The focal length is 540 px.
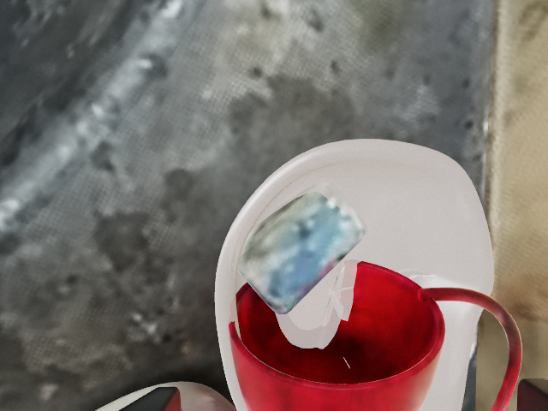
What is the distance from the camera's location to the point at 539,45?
0.14 meters

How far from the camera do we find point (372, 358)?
0.16m

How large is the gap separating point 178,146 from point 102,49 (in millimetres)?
29

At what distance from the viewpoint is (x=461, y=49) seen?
5.80 inches

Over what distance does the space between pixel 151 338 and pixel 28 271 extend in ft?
0.13

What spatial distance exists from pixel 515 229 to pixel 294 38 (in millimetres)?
85

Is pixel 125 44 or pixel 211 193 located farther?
pixel 211 193

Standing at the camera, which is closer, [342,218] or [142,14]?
[142,14]

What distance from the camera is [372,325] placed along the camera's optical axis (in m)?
0.16

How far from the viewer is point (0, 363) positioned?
135 millimetres

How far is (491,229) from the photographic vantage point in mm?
168

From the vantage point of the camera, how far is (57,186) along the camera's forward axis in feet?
0.42

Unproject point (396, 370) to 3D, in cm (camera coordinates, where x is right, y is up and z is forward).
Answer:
(3.5, -4.8, 15.6)

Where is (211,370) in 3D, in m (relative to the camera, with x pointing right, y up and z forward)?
(-0.019, -0.050, 0.165)

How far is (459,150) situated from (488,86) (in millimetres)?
20

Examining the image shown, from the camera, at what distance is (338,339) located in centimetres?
16.7

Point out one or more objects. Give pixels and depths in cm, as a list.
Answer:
- red cup (400, 332): 15.5 cm
